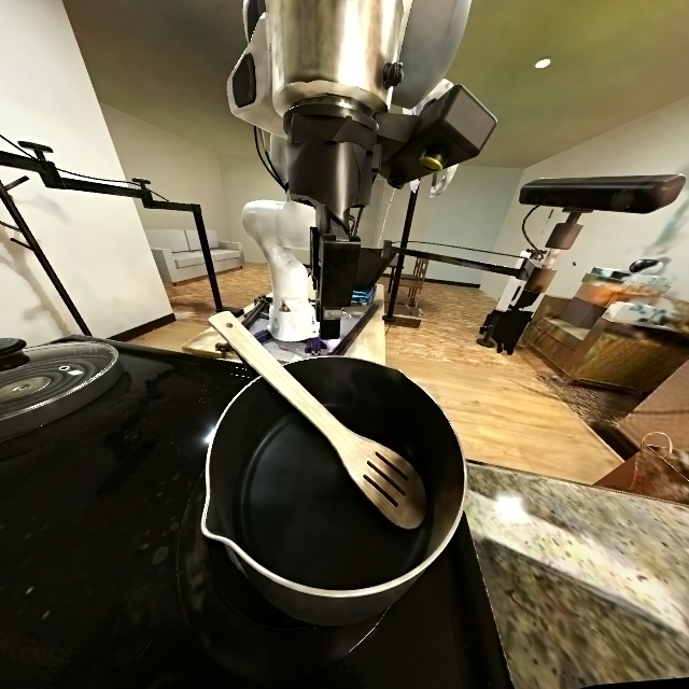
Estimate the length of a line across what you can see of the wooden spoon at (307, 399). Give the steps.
Physical size ≈ 29.9 cm
Edges: (219, 312), (424, 516)
Size in the image = √((424 − 219)² + (516 − 312)²) = 289 px
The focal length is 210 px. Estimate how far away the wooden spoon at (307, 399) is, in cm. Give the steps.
Depth = focal length × physical size / size in the image = 210 × 29.9 / 289 = 21.7 cm
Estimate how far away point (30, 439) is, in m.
0.254
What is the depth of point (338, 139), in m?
0.141
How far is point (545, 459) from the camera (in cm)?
129.2
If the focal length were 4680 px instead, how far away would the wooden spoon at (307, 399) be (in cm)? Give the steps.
Depth = focal length × physical size / size in the image = 4680 × 29.9 / 289 = 484.2 cm
